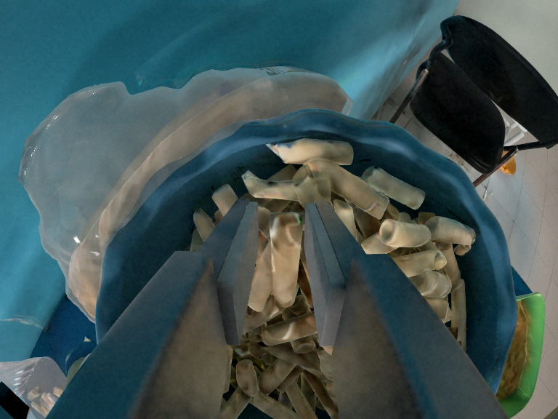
camera to the chair at (467, 82) distance pls Its depth is about 68.3 centimetres.
How far does the camera sit from the translucent bag at (150, 139)? 10.1 centimetres.
Let me know the depth of the green rectangular container at (532, 305). Roughly 13.0 centimetres.
Could you figure out which of the spot at (479, 144) and the rolled pastry at (282, 222) is farther away? Farther: the spot at (479, 144)
Roughly how far is the translucent bag at (150, 139) from the spot at (253, 172) in the actual scene? 6.6 centimetres or so.
